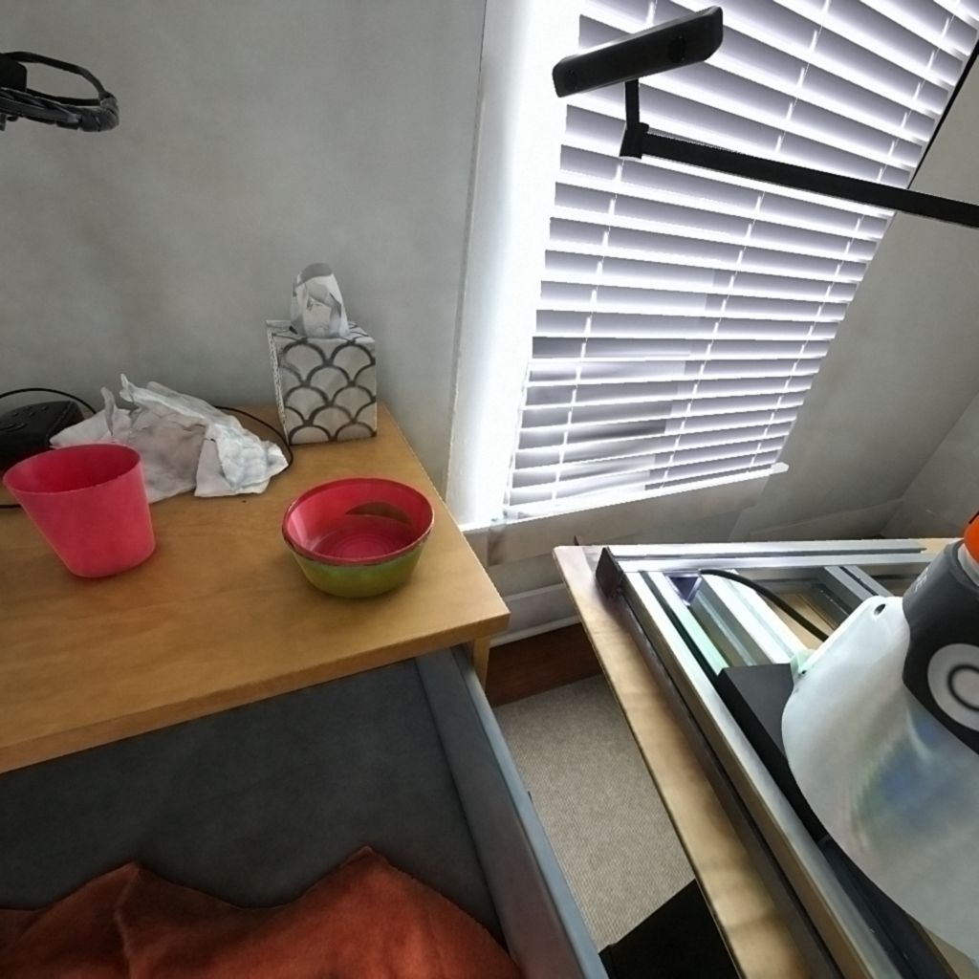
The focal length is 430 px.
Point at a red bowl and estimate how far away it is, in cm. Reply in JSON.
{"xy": [323, 528], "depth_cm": 40.4}
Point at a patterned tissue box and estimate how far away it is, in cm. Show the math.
Pixel: (307, 378)
Edges: (310, 264), (335, 441)
Apparent size = √((335 - 310)² + (441 - 264)²) = 179 px
True size ≈ 20.8 cm
Distance from the camera = focal length · true size / apparent size = 430 · 20.8 / 179 = 50.0 cm
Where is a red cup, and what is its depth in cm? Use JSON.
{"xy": [95, 504], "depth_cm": 30.6}
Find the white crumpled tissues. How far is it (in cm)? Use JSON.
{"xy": [212, 473], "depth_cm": 45.4}
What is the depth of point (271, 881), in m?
0.368
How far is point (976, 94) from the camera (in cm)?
91.8
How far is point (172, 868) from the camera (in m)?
0.368
